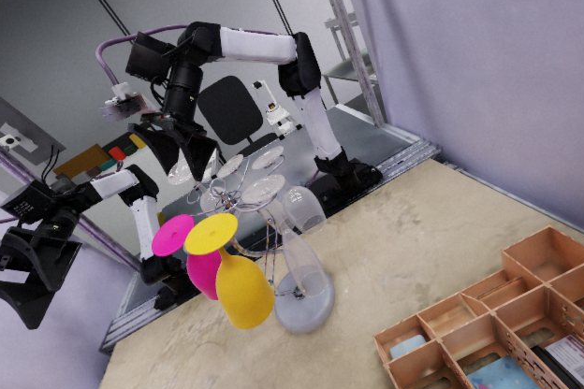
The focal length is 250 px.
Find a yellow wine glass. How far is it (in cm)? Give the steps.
Pixel: (241, 292)
Edge pixels: (204, 219), (258, 325)
Size in pixels = √((258 - 204)² + (325 - 219)²) = 119 px
True size ≈ 18.3 cm
Distance from the camera = focal length × true size / size in pixels = 250 × 18.3 / 119 = 38.4 cm
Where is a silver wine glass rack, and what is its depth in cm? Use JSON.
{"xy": [299, 318], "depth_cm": 53.0}
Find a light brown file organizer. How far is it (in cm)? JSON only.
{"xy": [503, 309], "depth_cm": 34.2}
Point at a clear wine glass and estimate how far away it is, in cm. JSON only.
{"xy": [294, 258], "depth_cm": 39.6}
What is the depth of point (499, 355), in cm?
36.7
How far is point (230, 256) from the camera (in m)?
0.37
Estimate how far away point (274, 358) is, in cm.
51.1
